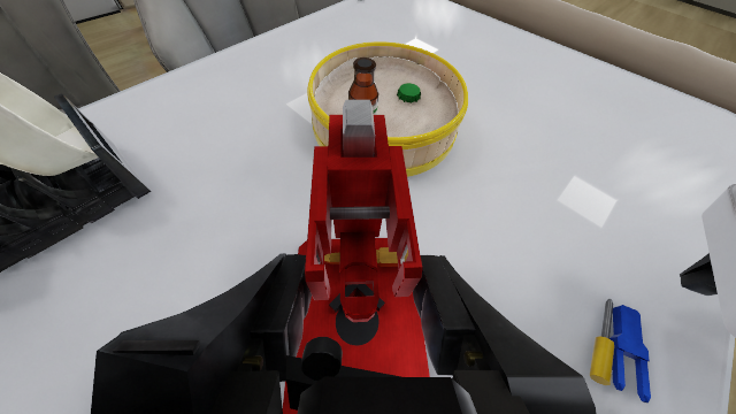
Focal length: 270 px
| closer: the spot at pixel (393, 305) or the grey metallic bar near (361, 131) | the grey metallic bar near (361, 131) |
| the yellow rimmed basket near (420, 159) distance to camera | 0.332 meters |
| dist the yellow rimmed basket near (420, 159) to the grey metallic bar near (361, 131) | 0.230 meters |
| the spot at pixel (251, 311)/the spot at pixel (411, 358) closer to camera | the spot at pixel (251, 311) |
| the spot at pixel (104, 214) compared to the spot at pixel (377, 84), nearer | the spot at pixel (104, 214) |
